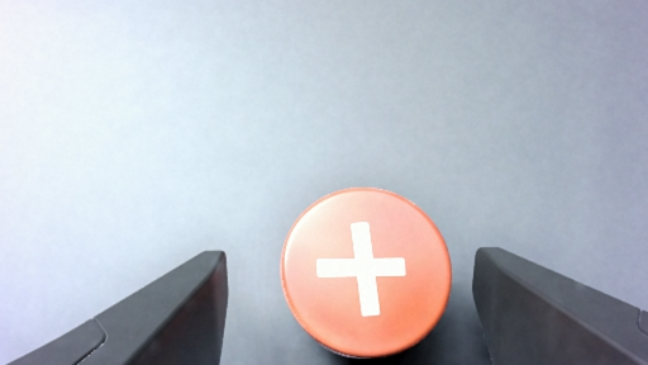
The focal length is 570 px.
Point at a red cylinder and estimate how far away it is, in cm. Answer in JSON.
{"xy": [382, 306], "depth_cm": 9.3}
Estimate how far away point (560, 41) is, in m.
0.146
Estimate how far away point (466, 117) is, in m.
0.139
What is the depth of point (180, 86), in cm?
14.1
